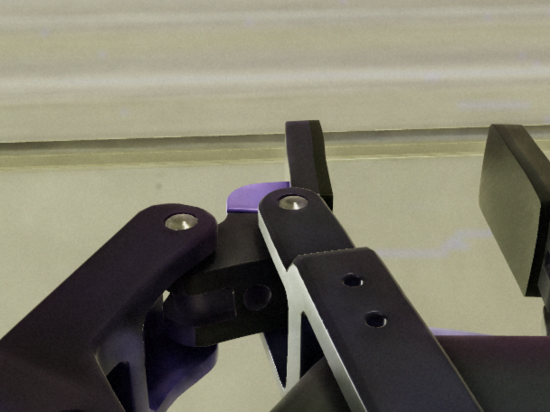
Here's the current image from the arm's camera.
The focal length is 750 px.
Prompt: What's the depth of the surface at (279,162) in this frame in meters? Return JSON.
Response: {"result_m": 0.279}

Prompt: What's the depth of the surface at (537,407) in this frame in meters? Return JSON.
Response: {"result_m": 0.088}

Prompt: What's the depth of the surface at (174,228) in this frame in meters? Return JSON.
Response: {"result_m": 0.118}

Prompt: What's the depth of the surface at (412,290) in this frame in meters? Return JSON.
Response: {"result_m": 0.285}

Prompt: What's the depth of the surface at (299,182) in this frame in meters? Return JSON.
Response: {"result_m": 0.138}

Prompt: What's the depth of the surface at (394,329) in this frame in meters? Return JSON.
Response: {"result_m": 0.089}

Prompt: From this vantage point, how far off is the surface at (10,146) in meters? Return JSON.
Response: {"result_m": 0.275}

